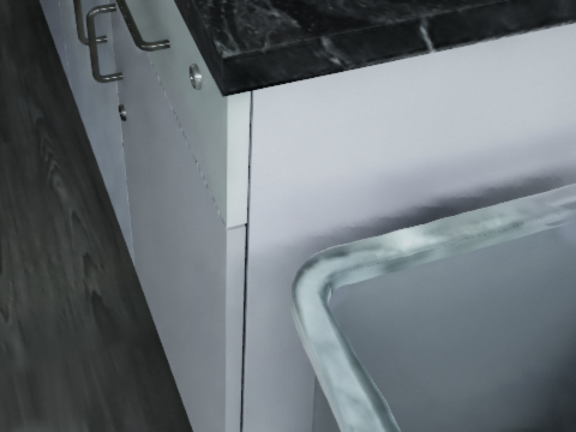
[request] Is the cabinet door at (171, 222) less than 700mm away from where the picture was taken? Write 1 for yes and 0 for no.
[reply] 0
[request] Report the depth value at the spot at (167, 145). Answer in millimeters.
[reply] 1062mm
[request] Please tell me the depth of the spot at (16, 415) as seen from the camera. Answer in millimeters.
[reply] 1491mm
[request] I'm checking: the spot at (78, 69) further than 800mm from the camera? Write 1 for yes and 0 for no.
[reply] 1
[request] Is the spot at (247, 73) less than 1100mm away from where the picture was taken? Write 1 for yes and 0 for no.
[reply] 1
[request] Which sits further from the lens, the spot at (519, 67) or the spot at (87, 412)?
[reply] The spot at (87, 412)
